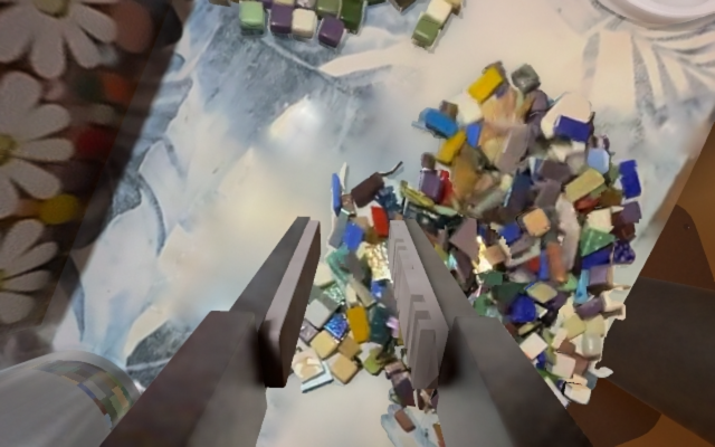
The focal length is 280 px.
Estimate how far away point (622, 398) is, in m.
0.572
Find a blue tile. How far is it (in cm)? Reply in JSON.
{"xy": [628, 173], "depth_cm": 16.0}
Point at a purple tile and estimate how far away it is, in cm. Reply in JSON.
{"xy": [428, 180], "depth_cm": 15.3}
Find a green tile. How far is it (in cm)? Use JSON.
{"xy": [251, 27], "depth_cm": 15.7}
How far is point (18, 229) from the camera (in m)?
0.132
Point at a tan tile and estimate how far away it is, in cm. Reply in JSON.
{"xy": [532, 226], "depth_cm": 14.4}
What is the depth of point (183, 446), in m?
0.022
